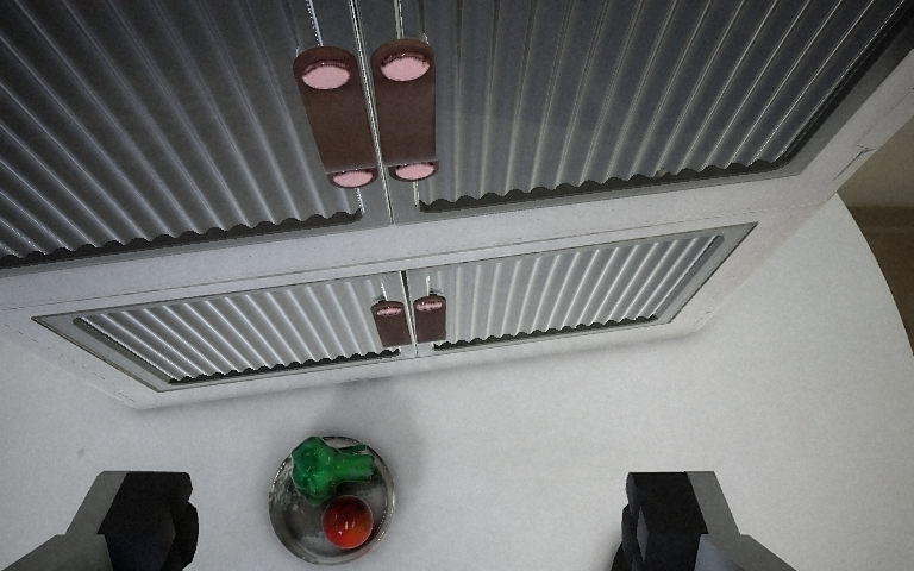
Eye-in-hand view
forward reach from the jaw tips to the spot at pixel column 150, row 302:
27.9 centimeters.
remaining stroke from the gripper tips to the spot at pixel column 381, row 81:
15.7 centimeters.
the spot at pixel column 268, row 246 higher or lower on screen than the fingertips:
Higher.
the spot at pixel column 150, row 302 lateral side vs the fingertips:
Left.
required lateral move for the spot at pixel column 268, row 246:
Left.
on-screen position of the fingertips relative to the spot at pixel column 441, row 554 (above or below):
Above.
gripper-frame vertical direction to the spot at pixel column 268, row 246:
Down.
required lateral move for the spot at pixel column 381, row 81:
Left.
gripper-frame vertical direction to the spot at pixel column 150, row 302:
Down.
